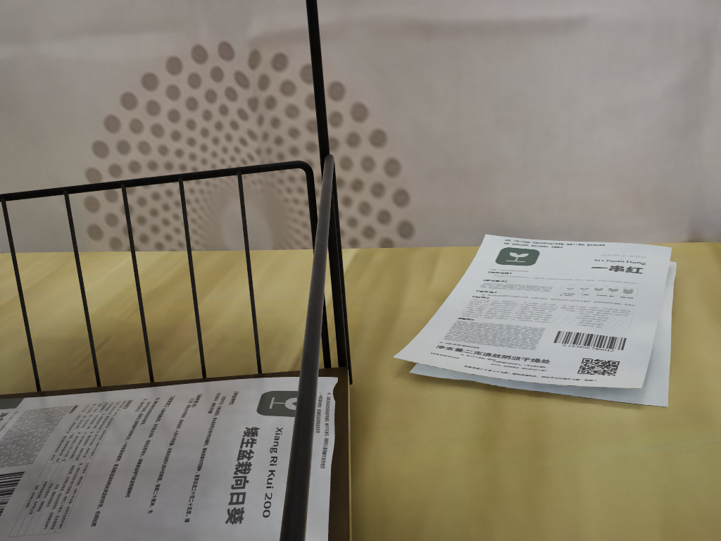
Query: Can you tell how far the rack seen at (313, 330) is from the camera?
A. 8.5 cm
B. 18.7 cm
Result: B.
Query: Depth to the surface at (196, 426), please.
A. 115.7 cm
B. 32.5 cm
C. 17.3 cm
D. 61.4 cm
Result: B.
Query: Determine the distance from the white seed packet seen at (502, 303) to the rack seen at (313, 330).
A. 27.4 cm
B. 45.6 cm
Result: A.
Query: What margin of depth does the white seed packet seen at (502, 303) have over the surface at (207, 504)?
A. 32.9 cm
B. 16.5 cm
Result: B.
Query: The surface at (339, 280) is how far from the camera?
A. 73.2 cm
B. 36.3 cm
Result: B.
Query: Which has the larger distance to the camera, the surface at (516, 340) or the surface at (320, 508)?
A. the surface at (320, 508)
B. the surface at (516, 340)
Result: B.
